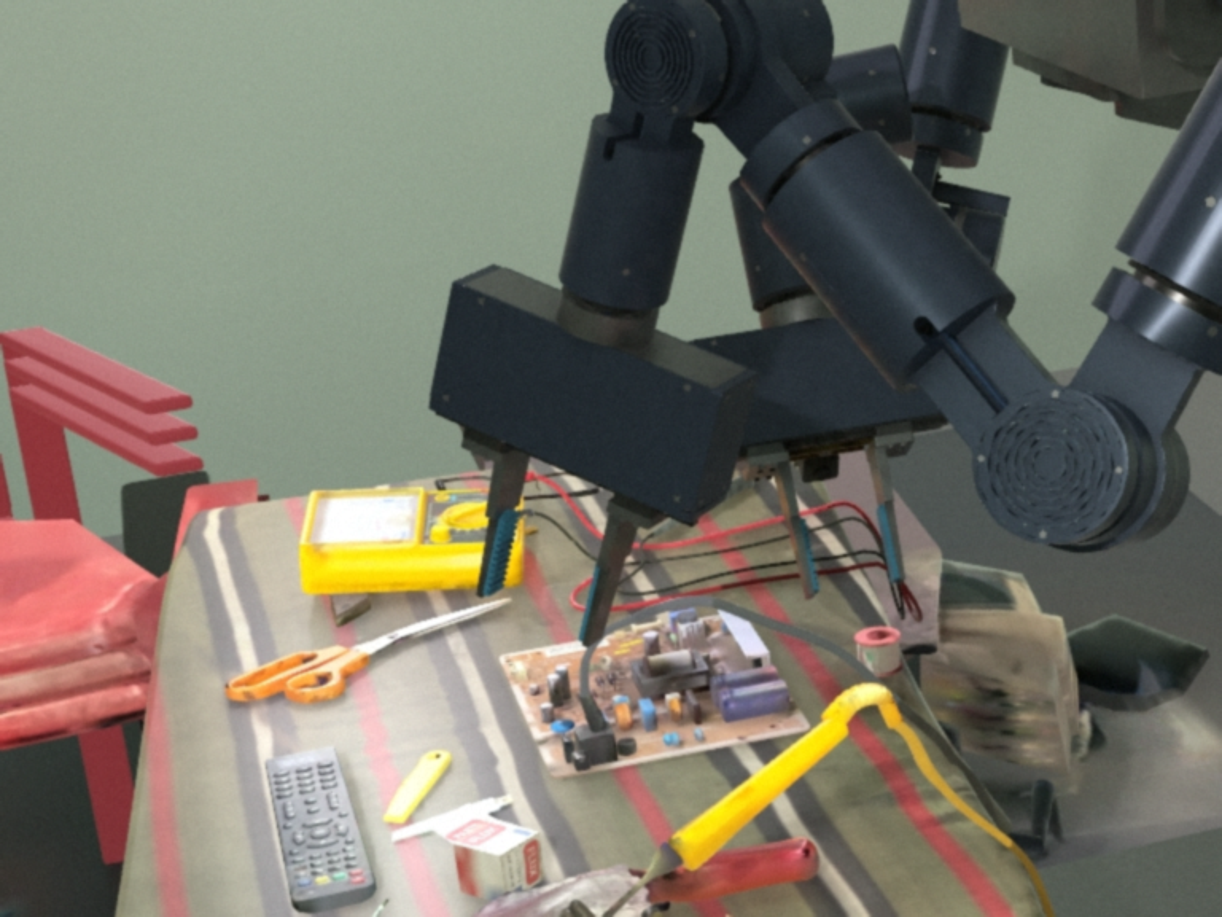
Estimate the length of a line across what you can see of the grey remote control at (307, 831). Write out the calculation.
Real span: about 4.6 cm
Edge pixels: (278, 838), (357, 822)
Apparent span = sqrt((357 - 278)^2 + (838 - 822)^2) = 81 px
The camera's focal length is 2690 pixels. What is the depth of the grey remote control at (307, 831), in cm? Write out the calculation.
Depth = focal length * real span / apparent span = 2690 * 4.6 / 81 = 152.8 cm
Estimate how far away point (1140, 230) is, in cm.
127.2
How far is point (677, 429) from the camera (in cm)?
133.9
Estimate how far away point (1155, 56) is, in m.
1.52
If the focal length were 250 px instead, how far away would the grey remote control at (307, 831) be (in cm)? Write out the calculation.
Depth = focal length * real span / apparent span = 250 * 4.6 / 81 = 14.2 cm
